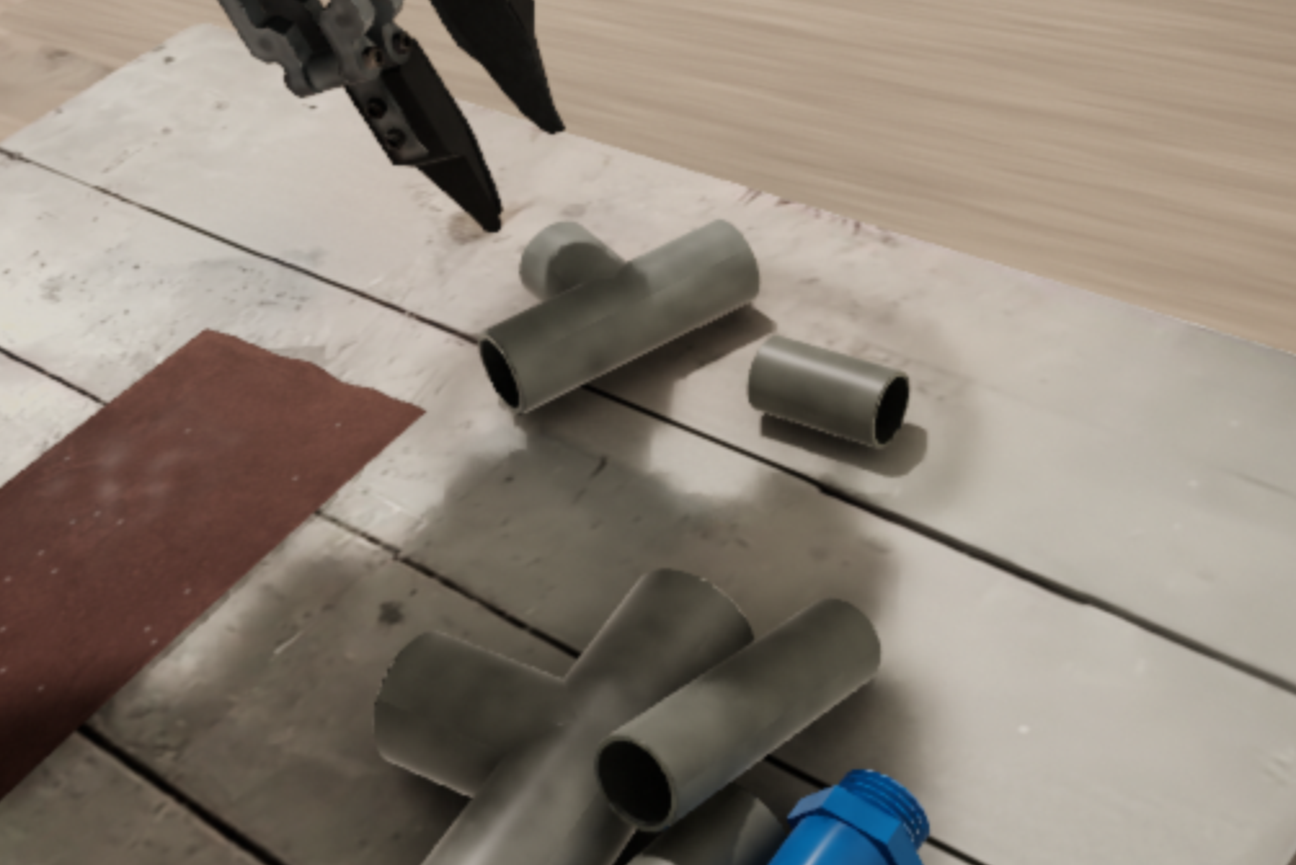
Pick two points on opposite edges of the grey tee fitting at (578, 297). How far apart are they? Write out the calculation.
Actual size ≈ 8.3 cm
Opposite edges: (478, 348), (730, 222)
Apparent size = sqrt((730 - 478)^2 + (348 - 222)^2) = 282 px
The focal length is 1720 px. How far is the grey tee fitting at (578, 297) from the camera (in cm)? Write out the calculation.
Distance from the camera = focal length * actual size / apparent size = 1720 * 8.3 / 282 = 50.6 cm
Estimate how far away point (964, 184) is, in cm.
100.3
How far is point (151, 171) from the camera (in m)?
0.65
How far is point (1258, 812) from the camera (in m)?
0.36
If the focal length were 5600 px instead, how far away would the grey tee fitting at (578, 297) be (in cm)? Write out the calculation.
Distance from the camera = focal length * actual size / apparent size = 5600 * 8.3 / 282 = 164.8 cm
